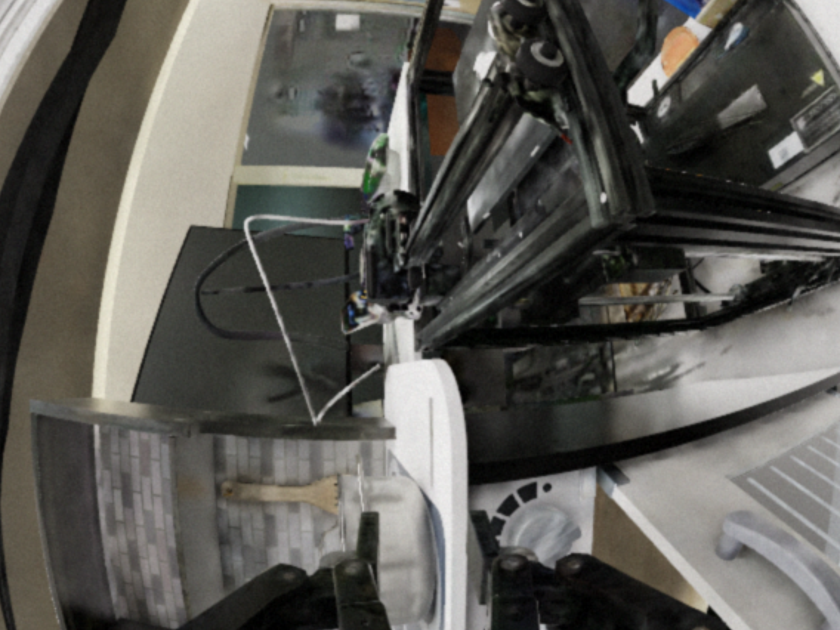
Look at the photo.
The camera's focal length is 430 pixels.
### How far do the arm's fingertips sit from the wooden spatula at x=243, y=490? I need it in millimeters. Tell me briefly.
Roughly 360 mm.

### left or right to line up w/ the surface at x=583, y=262? Tell me briefly.
Pretty sure it's right.

### Which direction, left or right, aligns the end effector with the surface at x=611, y=518? Tell me briefly.
I'm going with right.

